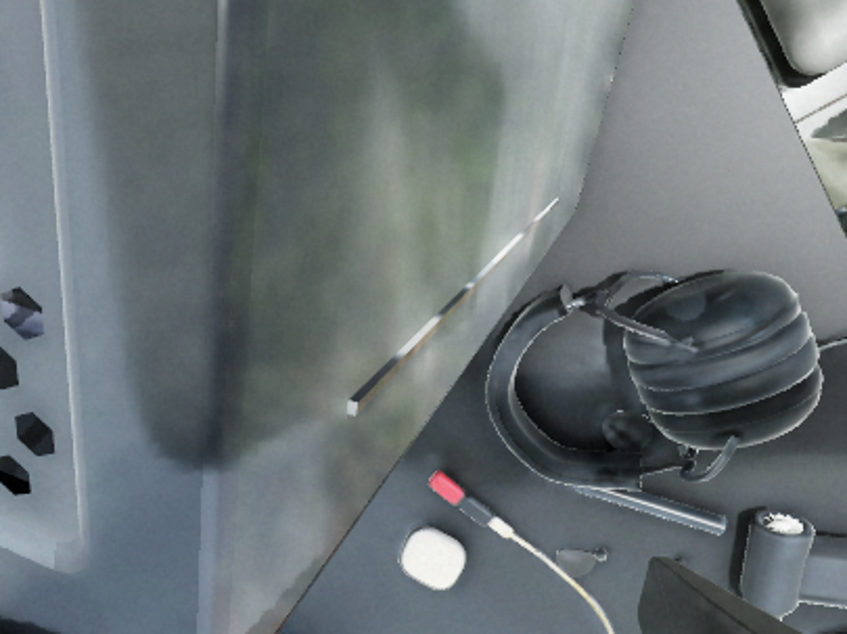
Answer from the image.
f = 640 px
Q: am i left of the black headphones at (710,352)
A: Yep
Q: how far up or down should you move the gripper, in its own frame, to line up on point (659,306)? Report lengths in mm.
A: The TCP, moving up or down in the gripper frame to center on point (659,306), needs to go 49 millimeters down.
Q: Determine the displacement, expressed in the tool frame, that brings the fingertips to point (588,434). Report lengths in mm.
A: In the end effector's own frame, reaching point (588,434) takes a move of 163 millimeters right, 178 millimeters down and 357 millimeters forward.
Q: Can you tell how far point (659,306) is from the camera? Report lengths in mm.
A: Point (659,306) appears at a camera distance of 402 millimeters.
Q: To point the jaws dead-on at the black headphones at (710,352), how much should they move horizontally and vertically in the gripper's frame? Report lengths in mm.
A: The sideways and vertical offset from the gripper's axis to the black headphones at (710,352) is 189 millimeters right and 64 millimeters down.
